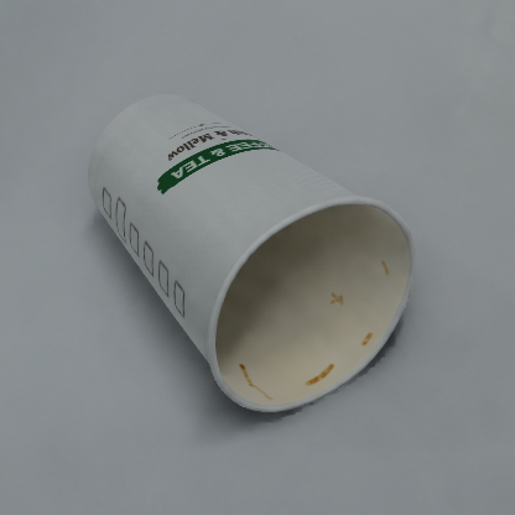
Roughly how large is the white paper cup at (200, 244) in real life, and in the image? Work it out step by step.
Real span ≈ 13.1 cm
Endpoints: (88, 184), (384, 343)
Apparent span = sqrt((384 - 88)^2 + (343 - 184)^2) = 336 px
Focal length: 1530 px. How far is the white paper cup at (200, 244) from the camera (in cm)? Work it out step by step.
Depth = focal length * real span / apparent span = 1530 * 13.1 / 336 = 59.7 cm
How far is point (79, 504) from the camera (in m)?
0.531
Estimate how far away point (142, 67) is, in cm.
70.5
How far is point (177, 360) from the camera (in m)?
0.576
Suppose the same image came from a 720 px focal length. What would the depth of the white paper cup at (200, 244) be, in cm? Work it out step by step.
Depth = focal length * real span / apparent span = 720 * 13.1 / 336 = 28.1 cm
